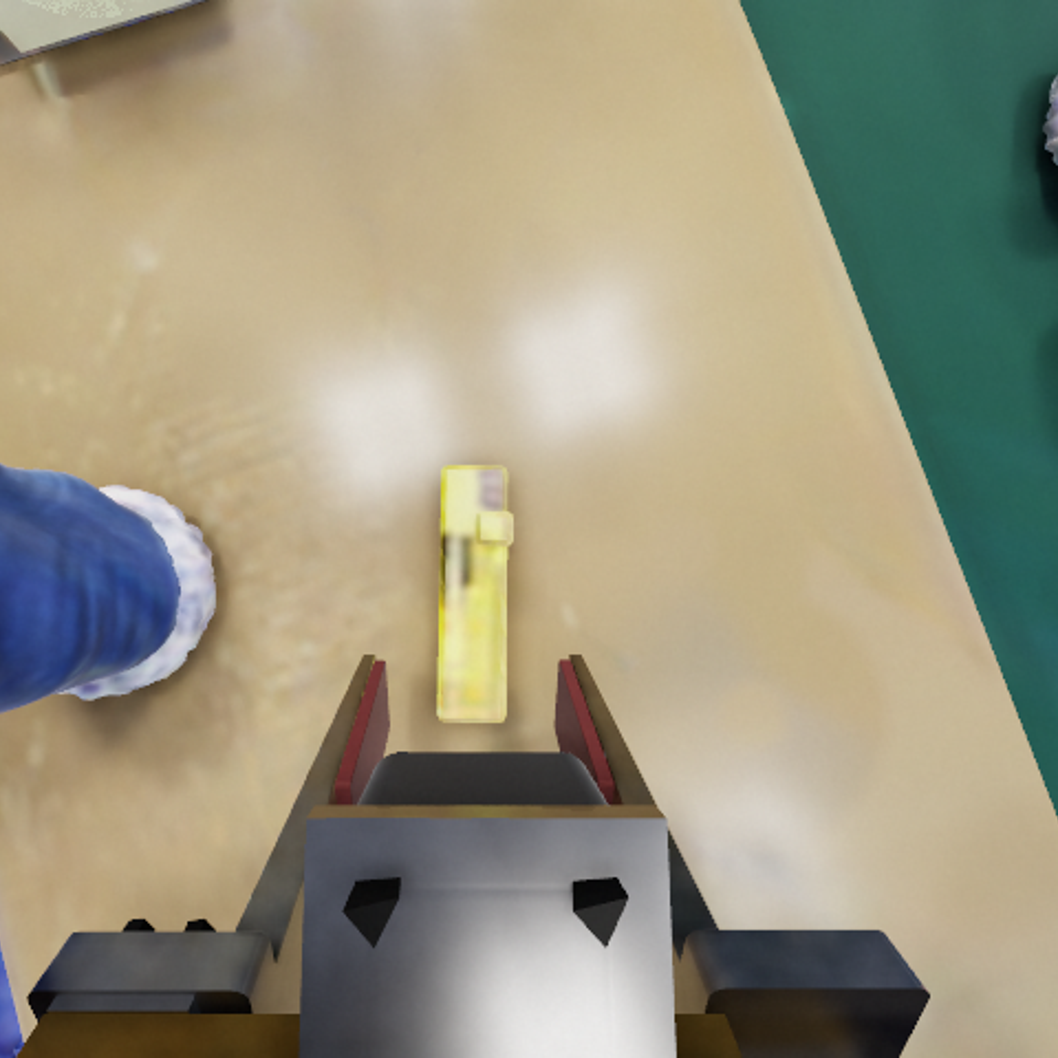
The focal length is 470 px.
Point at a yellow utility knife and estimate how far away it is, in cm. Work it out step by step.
Location: (481, 565)
Edges: (472, 722), (478, 465)
Apparent span = sqrt((478 - 472)^2 + (722 - 465)^2) = 257 px
True span ≈ 9.1 cm
Distance = focal length * true span / apparent span = 470 * 9.1 / 257 = 16.6 cm
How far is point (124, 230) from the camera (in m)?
0.185
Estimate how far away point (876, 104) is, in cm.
19.4
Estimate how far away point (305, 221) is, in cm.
18.5
